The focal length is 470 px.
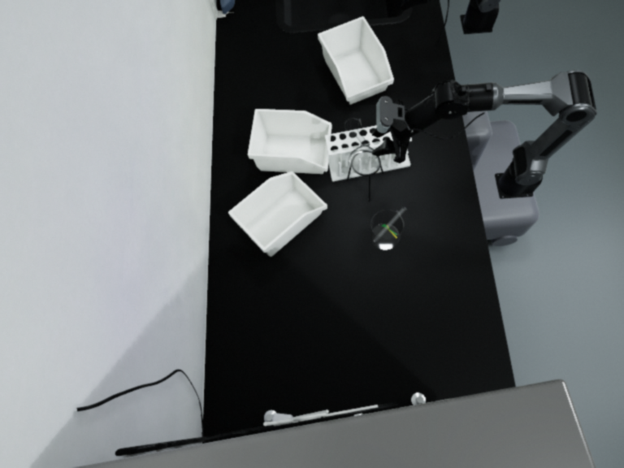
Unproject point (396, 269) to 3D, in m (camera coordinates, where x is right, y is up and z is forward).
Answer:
(0.230, -0.097, 1.296)

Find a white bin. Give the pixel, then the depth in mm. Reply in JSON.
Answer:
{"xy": [366, 64], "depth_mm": 1550}

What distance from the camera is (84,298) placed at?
26.75 inches

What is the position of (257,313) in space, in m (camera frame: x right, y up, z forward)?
(-0.148, -0.214, 1.278)

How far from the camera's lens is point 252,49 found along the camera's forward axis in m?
1.610

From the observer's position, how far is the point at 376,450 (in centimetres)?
50.3

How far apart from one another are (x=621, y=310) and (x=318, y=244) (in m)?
1.381

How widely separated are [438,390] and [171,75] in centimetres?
101.1

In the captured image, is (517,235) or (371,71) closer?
(371,71)

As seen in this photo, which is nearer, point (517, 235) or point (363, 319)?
point (363, 319)

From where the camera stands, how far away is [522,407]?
508mm

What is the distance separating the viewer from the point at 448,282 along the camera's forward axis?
1.273m

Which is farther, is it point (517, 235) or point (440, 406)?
point (517, 235)

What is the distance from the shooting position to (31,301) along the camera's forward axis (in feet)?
1.839

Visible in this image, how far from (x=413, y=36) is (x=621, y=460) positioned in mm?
1678

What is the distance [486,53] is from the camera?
2409 millimetres

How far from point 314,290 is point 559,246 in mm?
1280

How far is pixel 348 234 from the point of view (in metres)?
1.342
